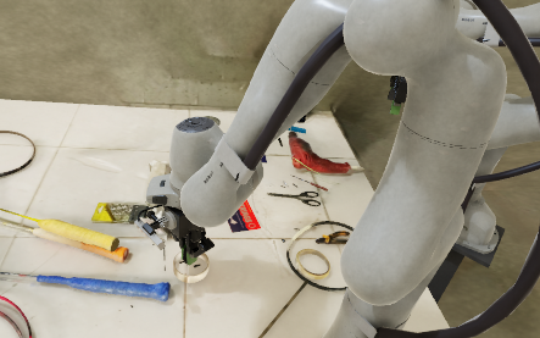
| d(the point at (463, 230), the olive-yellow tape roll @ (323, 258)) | 16.9in |
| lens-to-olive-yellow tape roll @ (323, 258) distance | 41.6in |
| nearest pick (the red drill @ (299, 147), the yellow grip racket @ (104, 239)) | The yellow grip racket |
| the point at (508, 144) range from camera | 39.7in |
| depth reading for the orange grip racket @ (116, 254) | 37.4in |
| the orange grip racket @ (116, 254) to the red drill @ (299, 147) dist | 26.9in |
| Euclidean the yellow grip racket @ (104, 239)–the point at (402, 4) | 30.9in |
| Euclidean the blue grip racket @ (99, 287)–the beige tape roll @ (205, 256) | 9.5in |
